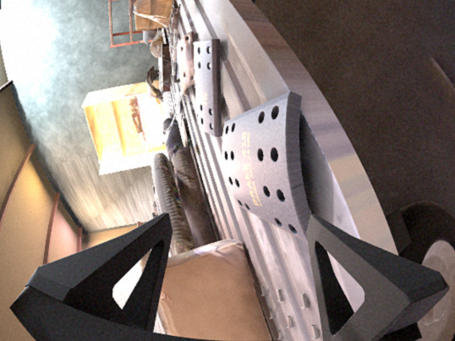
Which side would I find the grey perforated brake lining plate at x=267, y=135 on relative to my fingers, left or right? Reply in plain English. The grey perforated brake lining plate at x=267, y=135 lies to the gripper's right.
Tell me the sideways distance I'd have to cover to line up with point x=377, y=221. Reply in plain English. Seen from the wrist camera, point x=377, y=221 is offset from the fingertips by 0.130 m to the right.
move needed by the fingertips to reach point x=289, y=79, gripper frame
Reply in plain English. The fingertips will meet point x=289, y=79 after a gripper-frame move of 0.054 m to the right, 0.065 m up and 0.157 m forward.
